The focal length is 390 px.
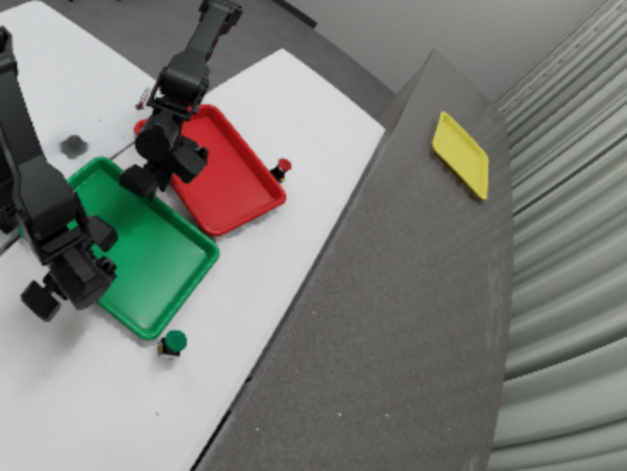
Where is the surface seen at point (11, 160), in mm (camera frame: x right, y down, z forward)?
(-336, -93, 337)

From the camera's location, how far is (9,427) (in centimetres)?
41.5

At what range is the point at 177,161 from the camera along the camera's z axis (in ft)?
2.077

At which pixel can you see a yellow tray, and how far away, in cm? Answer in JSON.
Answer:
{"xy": [453, 144], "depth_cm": 152.2}

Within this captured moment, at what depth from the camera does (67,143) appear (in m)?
0.727

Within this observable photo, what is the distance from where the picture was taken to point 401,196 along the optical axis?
1.100 metres

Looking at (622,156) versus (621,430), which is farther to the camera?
(622,156)

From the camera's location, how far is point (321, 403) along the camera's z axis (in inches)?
25.35

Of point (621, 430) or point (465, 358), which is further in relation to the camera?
point (465, 358)

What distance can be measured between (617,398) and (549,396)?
0.219 m

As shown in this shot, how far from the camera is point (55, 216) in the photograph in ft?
1.221

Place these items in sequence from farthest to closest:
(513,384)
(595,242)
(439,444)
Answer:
(595,242), (513,384), (439,444)

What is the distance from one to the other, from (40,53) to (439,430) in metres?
1.394

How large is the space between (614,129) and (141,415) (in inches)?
77.21

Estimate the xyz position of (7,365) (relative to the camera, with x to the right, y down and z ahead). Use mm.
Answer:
(-489, 207, 460)

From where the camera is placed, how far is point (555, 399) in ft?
2.716

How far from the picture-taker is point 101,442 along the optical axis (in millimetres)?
491

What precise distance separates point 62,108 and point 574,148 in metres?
2.001
